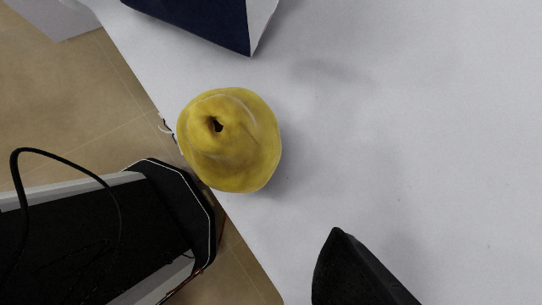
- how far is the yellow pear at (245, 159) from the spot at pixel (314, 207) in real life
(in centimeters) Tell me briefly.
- Looks like 9.2 centimeters.
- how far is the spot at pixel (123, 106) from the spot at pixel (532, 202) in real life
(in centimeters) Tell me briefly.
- Looks like 132.3 centimeters.
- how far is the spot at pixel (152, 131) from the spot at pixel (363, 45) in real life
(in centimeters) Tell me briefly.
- Looks like 101.3 centimeters.
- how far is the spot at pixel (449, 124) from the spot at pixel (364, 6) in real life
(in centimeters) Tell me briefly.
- Looks like 17.5 centimeters.
